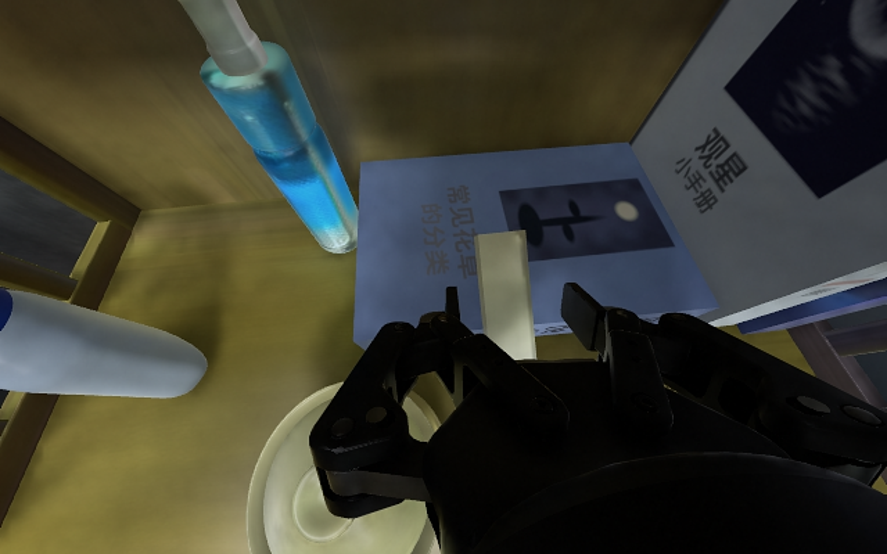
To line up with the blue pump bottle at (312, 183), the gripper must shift left.
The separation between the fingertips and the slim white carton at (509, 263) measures 20 mm.
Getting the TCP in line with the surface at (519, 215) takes 23 mm to the right and 35 mm up.
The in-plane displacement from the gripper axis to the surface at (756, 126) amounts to 148 mm to the right and 95 mm up.
